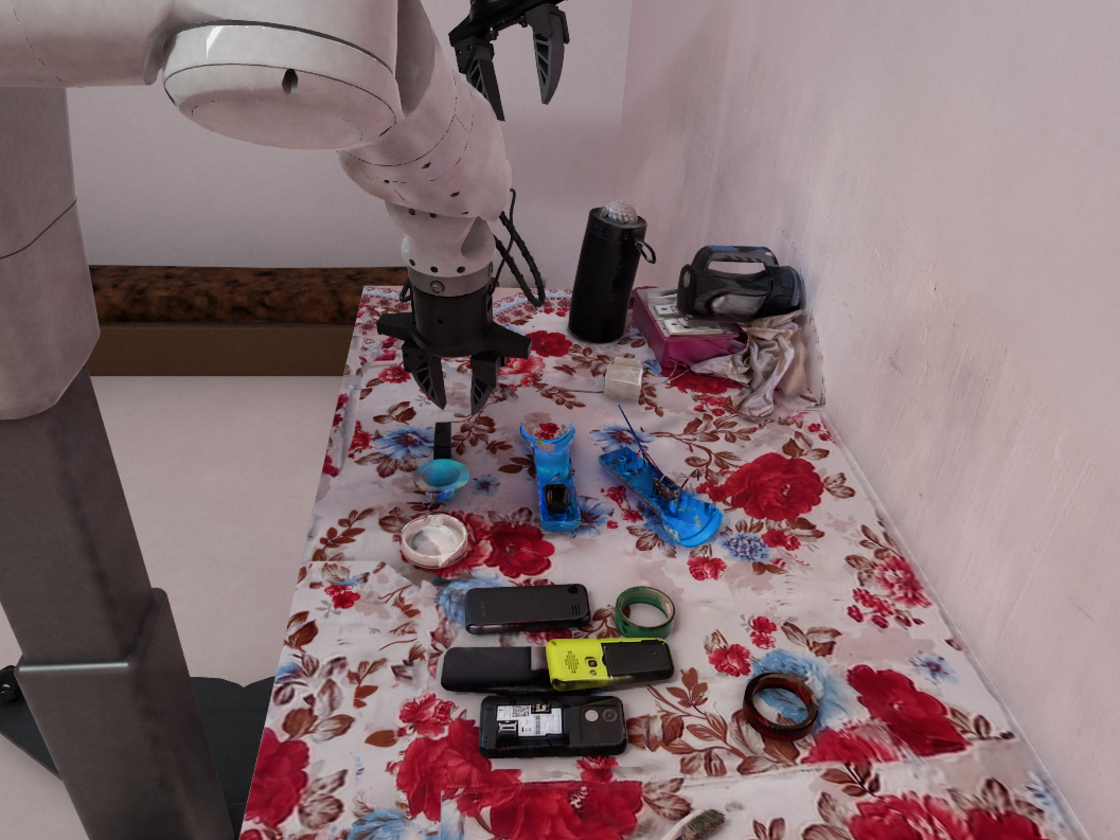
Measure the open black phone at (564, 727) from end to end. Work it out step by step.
Actual size ≈ 10.9 cm
Endpoints: (479, 727), (625, 727)
Size in pixels = 625 - 479 = 146 px
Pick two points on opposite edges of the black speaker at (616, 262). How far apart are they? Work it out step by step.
Actual size ≈ 19.0 cm
Endpoints: (598, 344), (630, 203)
Size in pixels = √((630 - 598)² + (344 - 203)²) = 145 px
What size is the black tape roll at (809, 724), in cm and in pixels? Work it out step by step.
Actual size ≈ 5.5 cm
Endpoints: (744, 699), (817, 714)
Size in pixels = √((817 - 744)² + (714 - 699)²) = 75 px
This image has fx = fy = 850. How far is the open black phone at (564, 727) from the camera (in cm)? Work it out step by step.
Depth = focal length · actual size / size in pixels = 850 · 10.9 / 146 = 63.5 cm
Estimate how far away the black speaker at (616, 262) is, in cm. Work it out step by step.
Depth = focal length · actual size / size in pixels = 850 · 19.0 / 145 = 111.4 cm
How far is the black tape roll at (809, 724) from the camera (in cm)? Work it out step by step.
Depth = focal length · actual size / size in pixels = 850 · 5.5 / 75 = 62.3 cm
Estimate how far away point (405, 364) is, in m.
0.830
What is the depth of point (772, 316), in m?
1.093
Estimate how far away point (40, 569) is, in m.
0.775
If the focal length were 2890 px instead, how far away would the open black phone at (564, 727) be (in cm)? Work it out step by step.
Depth = focal length · actual size / size in pixels = 2890 · 10.9 / 146 = 215.8 cm
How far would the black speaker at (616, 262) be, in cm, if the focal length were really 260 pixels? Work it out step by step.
Depth = focal length · actual size / size in pixels = 260 · 19.0 / 145 = 34.1 cm
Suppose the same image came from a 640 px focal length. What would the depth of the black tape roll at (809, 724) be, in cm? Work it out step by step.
Depth = focal length · actual size / size in pixels = 640 · 5.5 / 75 = 46.9 cm
